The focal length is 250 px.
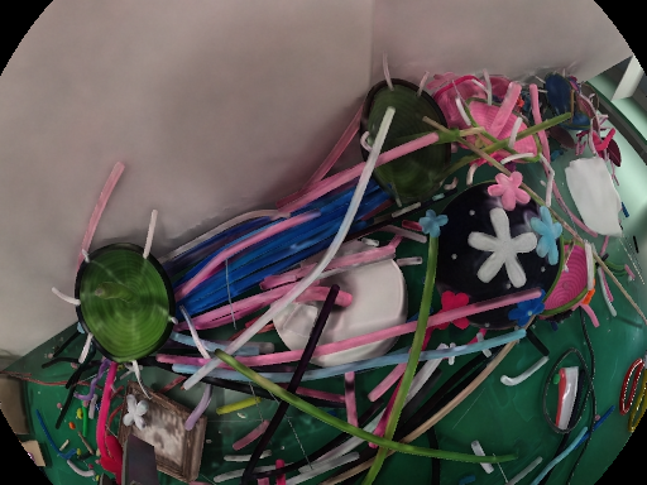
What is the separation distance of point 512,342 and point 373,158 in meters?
0.19

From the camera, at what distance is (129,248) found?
179mm

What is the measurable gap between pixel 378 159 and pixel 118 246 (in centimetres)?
24.1

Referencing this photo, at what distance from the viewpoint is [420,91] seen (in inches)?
8.11

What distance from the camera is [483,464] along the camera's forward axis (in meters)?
0.13

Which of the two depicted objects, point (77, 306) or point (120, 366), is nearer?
point (77, 306)

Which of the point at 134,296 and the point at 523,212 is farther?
the point at 134,296

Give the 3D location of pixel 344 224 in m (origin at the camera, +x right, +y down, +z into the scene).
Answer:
(0.016, -0.014, 0.197)

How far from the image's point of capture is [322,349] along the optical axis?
182mm

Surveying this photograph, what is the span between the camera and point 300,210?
9.26 inches

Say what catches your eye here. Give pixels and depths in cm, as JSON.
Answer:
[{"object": "pink pipe cleaner strand", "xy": [531, 292], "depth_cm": 13.5}, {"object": "green disc", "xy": [135, 315], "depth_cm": 19.9}, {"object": "crossed green pipe cleaner", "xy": [327, 419], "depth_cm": 14.5}]

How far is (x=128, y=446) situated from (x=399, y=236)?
0.28m

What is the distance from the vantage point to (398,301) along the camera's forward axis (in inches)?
7.98

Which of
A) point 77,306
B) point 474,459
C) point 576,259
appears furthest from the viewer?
point 576,259

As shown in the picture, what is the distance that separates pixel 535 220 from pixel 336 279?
0.17 metres

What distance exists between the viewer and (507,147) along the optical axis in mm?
179

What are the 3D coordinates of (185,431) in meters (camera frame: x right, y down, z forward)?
(-0.130, 0.178, 0.163)

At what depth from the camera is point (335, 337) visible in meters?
0.20
